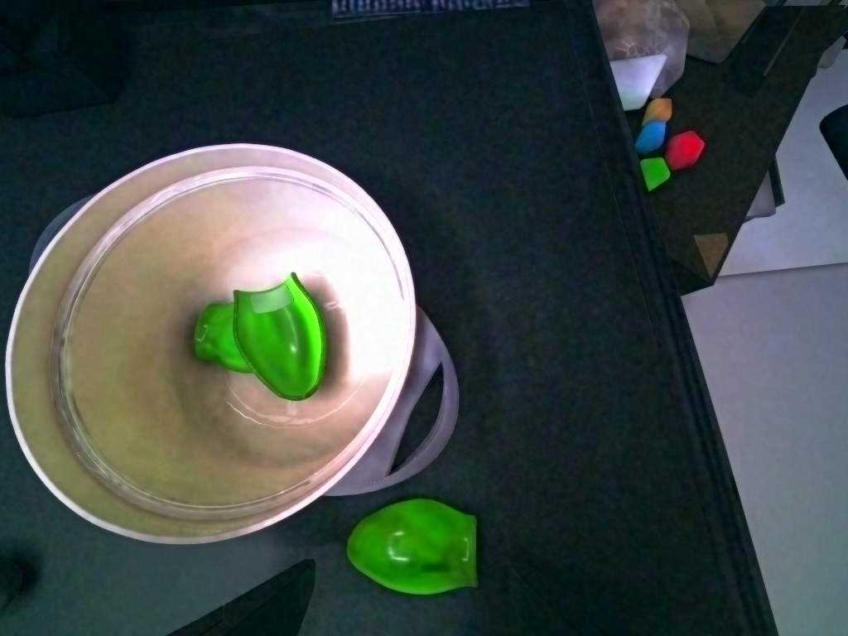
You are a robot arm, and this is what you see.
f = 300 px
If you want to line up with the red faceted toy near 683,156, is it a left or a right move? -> right
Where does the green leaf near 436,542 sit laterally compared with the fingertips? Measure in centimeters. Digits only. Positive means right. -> +1.0
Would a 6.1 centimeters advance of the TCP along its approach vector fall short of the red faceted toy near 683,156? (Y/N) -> Y
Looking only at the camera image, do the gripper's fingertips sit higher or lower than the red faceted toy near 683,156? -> lower
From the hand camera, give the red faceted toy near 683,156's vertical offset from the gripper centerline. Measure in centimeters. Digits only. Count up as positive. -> +24.3
